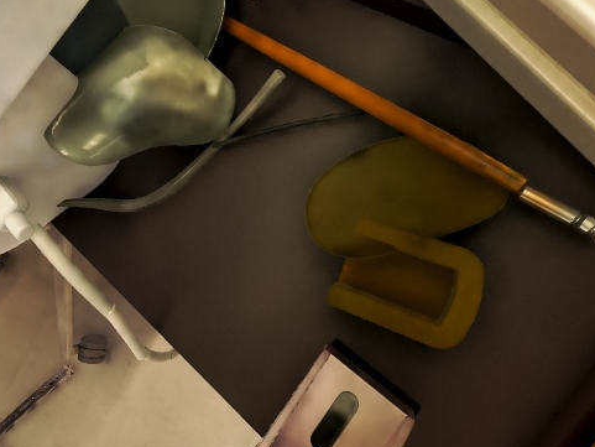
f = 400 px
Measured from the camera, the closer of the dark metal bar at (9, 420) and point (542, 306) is point (542, 306).
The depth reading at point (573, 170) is 0.122 m.
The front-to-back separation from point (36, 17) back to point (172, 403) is 0.884 m.
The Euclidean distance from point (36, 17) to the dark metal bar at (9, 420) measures 1.326 m.
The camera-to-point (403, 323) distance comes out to 0.120 m.
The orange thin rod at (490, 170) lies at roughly 0.112 m from the camera.
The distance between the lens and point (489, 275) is 0.126 m.
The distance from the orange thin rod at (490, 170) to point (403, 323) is 0.047 m.
